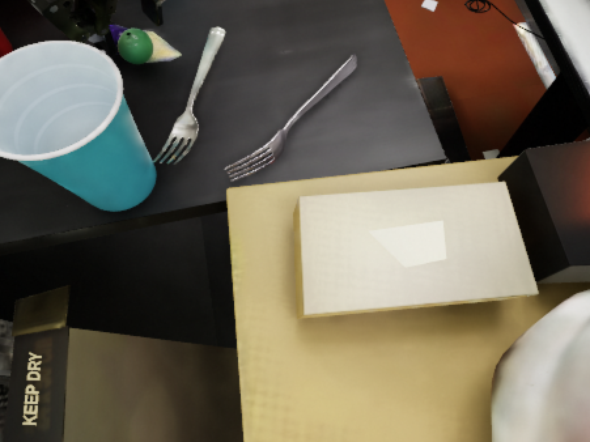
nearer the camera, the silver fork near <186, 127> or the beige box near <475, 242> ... the beige box
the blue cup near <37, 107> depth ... 33.7 cm
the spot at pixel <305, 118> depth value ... 41.9 cm
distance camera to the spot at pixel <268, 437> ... 28.8 cm
